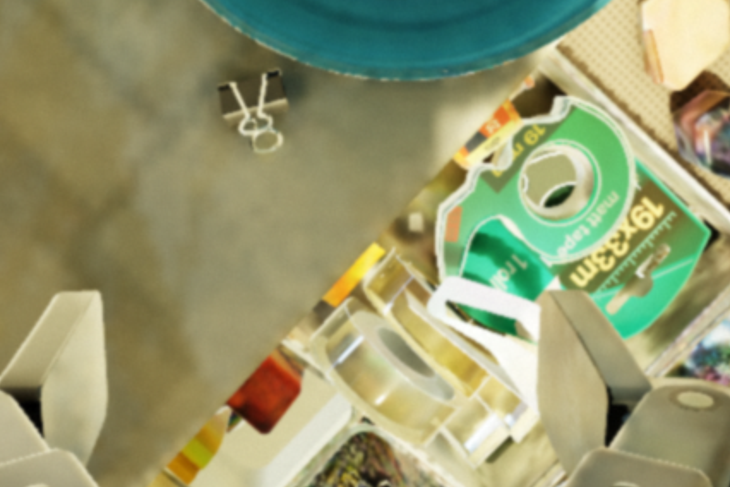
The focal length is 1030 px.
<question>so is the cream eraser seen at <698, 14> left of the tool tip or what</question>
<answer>No</answer>
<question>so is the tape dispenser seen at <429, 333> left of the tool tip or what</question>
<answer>No</answer>
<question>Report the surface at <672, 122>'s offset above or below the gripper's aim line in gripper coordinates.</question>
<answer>Down: 21 mm</answer>
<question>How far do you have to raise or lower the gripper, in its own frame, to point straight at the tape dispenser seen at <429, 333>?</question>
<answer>Down: 90 mm</answer>
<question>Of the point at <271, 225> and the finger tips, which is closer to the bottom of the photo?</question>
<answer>The finger tips</answer>
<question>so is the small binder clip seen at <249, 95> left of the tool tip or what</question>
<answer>Yes</answer>
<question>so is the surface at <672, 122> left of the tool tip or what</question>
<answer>No</answer>
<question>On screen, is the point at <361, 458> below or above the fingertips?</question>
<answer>Below</answer>
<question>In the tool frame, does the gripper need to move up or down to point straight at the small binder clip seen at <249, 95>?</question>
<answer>Up</answer>
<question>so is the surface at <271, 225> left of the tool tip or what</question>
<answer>Yes</answer>
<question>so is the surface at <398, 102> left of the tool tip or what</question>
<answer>No</answer>
